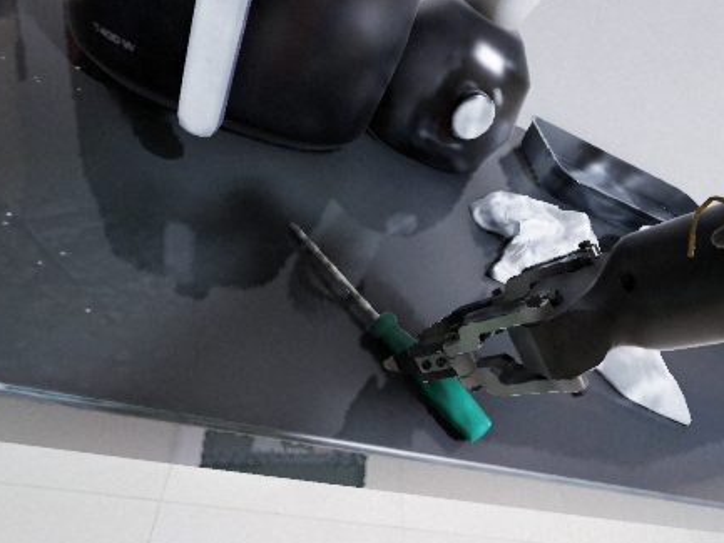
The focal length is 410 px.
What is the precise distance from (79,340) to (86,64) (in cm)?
25.8

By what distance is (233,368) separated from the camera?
0.219 m

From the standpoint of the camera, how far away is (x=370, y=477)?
10.14 inches

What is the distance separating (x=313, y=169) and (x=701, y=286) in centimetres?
30.0

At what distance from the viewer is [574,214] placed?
0.511m

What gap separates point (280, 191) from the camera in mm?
333

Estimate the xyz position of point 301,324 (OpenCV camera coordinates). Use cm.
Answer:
(-3.8, 3.5, 25.7)

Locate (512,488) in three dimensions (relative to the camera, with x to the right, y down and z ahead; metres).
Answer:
(0.104, 0.151, 0.278)

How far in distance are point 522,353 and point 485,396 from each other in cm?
12.3

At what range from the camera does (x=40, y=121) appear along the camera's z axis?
27.3 cm

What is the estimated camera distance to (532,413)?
29.5 cm

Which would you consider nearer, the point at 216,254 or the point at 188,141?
the point at 216,254

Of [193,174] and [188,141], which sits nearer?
[193,174]

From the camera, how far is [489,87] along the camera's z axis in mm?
410

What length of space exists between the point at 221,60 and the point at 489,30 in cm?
27.9

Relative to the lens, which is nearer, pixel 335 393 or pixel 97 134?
pixel 335 393

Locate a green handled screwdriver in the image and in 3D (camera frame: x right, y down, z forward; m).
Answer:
(474, 420), at (0.067, 0.090, 0.242)

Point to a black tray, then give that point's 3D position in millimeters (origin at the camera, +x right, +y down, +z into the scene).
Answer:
(624, 208), at (368, -88, 583)

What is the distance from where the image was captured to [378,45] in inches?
12.58
